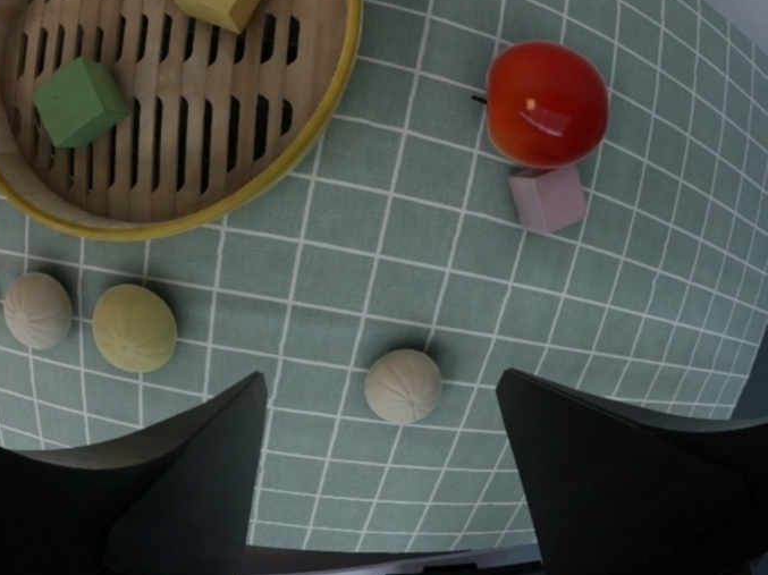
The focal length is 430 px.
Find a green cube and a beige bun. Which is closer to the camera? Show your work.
Green cube: pixel (83, 83), depth ≈ 16.4 cm
Beige bun: pixel (397, 377), depth ≈ 25.3 cm
Comparison: 16.4 < 25.3
Closer to the camera: green cube
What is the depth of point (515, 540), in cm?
35.9
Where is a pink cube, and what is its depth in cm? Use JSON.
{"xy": [562, 192], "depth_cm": 22.3}
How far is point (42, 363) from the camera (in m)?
0.269
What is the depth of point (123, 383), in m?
0.278
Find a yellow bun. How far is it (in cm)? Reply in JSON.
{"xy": [143, 340], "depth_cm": 23.1}
